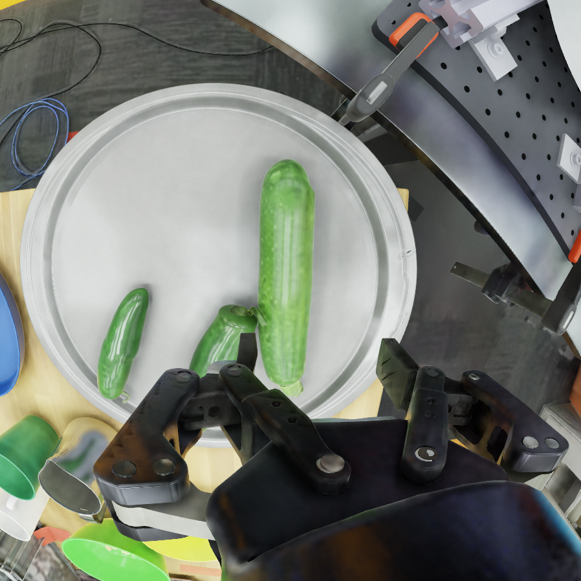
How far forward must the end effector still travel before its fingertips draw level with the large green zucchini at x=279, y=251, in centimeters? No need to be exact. about 7 centimeters
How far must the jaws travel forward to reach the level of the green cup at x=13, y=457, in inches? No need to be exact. about 1 inch
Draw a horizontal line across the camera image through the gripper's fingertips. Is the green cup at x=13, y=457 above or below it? below
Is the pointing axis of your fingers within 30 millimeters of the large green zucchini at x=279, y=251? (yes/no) no
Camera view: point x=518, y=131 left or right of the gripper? right
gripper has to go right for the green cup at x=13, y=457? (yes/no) no
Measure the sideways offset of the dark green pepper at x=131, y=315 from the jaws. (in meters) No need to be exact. left by 0.13 meters
